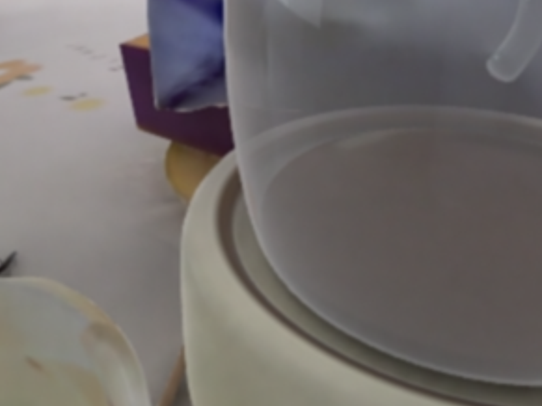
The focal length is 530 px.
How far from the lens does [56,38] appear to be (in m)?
0.728

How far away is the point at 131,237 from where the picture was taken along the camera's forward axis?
312 mm

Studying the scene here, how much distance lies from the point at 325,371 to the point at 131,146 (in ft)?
1.125

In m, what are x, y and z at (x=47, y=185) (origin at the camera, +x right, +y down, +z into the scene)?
(-0.159, -0.013, 0.367)

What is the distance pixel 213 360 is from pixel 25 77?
0.549m

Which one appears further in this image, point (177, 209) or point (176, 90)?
point (177, 209)

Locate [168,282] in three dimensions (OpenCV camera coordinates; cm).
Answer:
(-5.5, 4.1, 27.8)

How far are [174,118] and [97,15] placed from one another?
607 millimetres

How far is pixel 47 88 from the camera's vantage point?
0.543 meters

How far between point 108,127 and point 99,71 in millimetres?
171

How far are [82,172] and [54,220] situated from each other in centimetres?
6.4

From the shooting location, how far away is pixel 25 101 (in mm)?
511

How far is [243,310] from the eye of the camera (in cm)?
12.5

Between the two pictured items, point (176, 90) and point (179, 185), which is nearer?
point (176, 90)

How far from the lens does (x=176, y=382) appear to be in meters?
0.214

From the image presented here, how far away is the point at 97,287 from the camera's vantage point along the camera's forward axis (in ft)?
0.900

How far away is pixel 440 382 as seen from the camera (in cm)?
11.8

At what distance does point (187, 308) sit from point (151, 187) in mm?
227

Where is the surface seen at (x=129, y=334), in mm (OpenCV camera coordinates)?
(-67, 60, 247)

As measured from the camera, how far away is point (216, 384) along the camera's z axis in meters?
0.135
